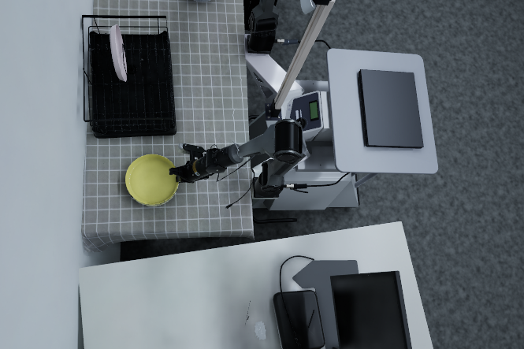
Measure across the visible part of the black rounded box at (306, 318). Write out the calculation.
Physical size: about 10.6 cm
Edge pixels: (291, 322), (320, 315)
Apparent size = sqrt((320 - 291)^2 + (322 - 315)^2) = 30 px
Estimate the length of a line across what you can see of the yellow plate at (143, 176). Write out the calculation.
Physical size: about 18.0 cm
Edge pixels: (146, 155), (156, 203)
Apparent size = sqrt((156 - 146)^2 + (203 - 155)^2) = 49 px
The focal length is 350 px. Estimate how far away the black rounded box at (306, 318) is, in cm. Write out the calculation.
Distance = focal length * physical size / apparent size = 350 * 10.6 / 30 = 123.7 cm
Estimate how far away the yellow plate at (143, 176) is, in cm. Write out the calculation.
Distance = focal length * physical size / apparent size = 350 * 18.0 / 49 = 128.6 cm
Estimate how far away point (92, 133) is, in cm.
126.2
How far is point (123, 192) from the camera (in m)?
1.234
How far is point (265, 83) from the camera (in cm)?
146.0
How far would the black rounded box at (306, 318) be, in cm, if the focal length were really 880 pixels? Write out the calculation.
Distance = focal length * physical size / apparent size = 880 * 10.6 / 30 = 310.9 cm
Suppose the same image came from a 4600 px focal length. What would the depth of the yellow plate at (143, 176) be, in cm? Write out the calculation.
Distance = focal length * physical size / apparent size = 4600 * 18.0 / 49 = 1689.8 cm
